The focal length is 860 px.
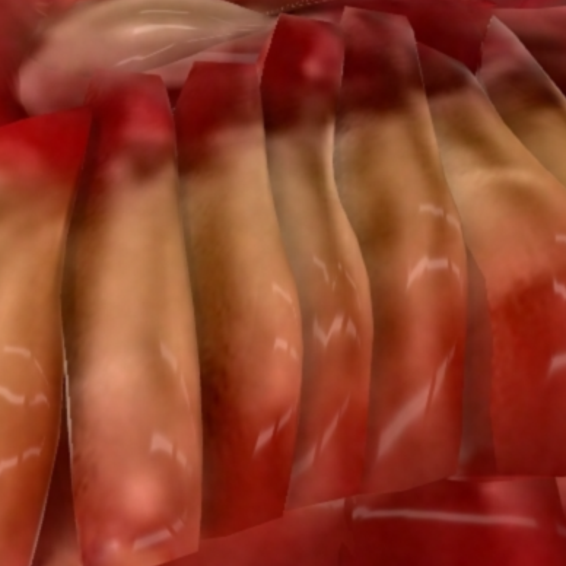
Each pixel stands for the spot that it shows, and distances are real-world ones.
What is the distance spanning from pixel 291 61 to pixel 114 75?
0.038 metres

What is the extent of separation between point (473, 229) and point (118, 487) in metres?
0.070

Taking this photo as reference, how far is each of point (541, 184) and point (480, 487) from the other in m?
0.058

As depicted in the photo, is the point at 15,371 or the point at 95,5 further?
the point at 95,5

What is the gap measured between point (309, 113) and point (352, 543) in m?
0.082

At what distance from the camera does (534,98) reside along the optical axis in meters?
0.160

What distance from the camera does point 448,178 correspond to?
15.4cm

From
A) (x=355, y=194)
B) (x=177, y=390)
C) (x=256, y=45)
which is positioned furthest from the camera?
(x=256, y=45)

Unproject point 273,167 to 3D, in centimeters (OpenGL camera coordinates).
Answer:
(-0.2, 2.2, -16.0)

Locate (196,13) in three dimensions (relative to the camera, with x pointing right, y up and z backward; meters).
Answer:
(-0.019, 0.060, -0.191)

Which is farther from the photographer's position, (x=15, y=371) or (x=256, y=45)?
(x=256, y=45)

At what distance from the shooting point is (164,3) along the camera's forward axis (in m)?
0.192

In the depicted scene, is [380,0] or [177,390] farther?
[380,0]

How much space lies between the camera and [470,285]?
0.147 m

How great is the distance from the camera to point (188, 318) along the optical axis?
13.7cm

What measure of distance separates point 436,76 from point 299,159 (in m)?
0.037

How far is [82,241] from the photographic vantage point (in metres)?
0.154

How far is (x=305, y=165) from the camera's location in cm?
15.7

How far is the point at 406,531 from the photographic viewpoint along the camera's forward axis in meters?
0.161

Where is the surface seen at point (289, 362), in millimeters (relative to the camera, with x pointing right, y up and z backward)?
(1, -12, -130)

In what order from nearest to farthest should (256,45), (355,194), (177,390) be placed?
(177,390) → (355,194) → (256,45)

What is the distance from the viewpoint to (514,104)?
161 mm

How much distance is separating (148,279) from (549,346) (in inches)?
2.55
